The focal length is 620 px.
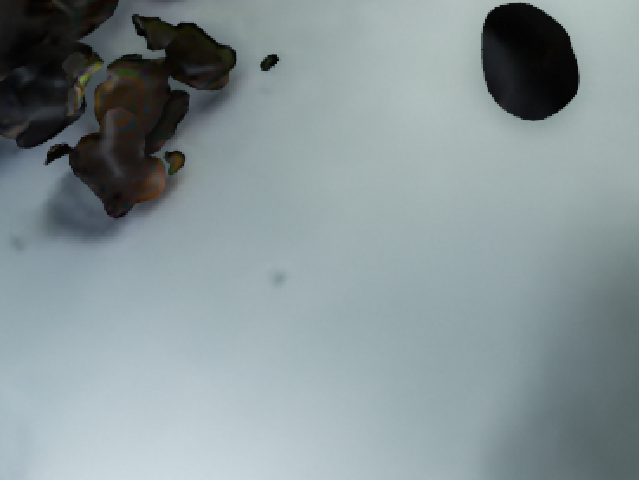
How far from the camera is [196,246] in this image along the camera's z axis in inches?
9.36

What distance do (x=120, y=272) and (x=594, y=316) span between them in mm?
167

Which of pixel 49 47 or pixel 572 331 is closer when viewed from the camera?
pixel 572 331

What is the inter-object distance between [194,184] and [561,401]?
152 mm

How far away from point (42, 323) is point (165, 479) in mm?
69

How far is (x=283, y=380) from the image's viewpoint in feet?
0.708

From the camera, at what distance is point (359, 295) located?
22.2 cm

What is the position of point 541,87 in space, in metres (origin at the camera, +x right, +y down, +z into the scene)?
(0.088, -0.060, 0.231)

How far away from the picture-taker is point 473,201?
229 millimetres

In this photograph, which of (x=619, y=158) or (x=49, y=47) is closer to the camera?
(x=619, y=158)

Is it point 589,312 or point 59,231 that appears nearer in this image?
point 589,312

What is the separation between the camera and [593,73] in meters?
0.242

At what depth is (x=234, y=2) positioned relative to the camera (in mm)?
281

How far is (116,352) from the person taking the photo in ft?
0.747

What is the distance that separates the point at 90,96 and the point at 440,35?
0.150 metres

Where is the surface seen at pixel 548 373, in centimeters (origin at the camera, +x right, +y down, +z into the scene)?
(7.6, 4.3, 20.3)

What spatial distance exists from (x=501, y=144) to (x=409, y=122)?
0.125 ft

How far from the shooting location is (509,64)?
9.22 inches

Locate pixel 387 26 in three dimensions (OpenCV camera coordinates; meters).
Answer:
(0.030, -0.095, 0.265)

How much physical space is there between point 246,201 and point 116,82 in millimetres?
75

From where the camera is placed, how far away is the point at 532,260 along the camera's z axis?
8.56 inches
